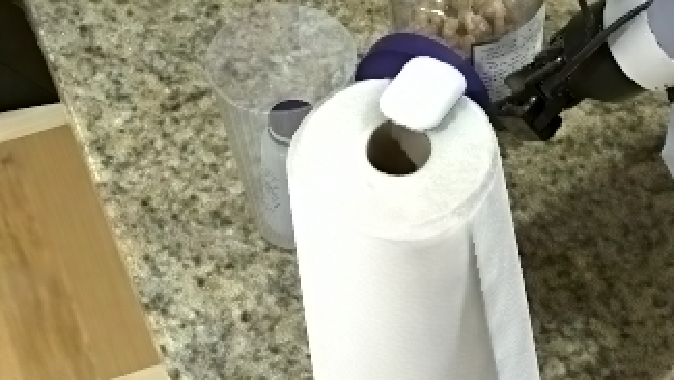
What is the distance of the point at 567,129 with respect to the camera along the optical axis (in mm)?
1934

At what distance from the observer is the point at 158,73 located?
2002mm

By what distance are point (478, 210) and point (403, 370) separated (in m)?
0.146

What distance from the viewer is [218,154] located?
6.358ft

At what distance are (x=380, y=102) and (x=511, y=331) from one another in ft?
0.612

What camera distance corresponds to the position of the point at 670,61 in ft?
5.360

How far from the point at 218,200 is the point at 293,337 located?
154 mm

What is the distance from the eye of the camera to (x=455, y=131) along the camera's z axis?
156.1 centimetres

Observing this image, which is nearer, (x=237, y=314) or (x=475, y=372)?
(x=475, y=372)

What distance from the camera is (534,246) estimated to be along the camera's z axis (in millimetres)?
1856

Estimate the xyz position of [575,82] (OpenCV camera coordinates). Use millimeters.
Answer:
(173, -78, 1712)

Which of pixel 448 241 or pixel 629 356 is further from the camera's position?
pixel 629 356

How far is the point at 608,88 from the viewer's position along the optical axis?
1.699 meters

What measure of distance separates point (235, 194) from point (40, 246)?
0.201 m

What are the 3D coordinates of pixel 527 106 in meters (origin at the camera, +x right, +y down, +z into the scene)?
(0.139, -0.060, 1.724)

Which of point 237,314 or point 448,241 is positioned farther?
point 237,314

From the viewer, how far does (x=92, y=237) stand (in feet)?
6.603

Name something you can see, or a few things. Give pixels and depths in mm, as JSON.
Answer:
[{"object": "white paper towel roll", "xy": [382, 243], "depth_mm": 1514}, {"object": "small white case", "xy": [438, 86], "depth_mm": 1566}]
